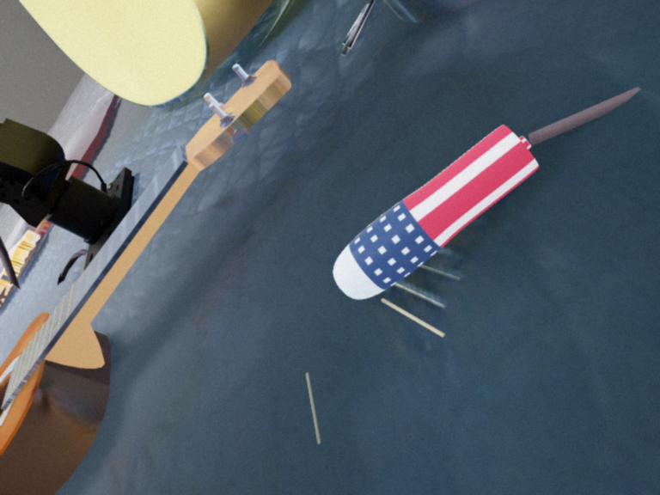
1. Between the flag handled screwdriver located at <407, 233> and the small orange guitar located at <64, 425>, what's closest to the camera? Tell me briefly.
Going with the flag handled screwdriver.
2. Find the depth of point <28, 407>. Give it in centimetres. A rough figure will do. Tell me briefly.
Looks like 37 cm.
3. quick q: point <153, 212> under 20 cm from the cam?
no
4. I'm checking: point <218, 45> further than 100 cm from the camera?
no
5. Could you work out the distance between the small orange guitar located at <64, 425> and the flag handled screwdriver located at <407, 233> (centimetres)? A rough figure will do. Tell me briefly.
~32 cm
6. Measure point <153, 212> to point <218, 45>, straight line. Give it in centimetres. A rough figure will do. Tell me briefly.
approx 28 cm
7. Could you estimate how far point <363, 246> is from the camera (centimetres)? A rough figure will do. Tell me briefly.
That's 22 cm.
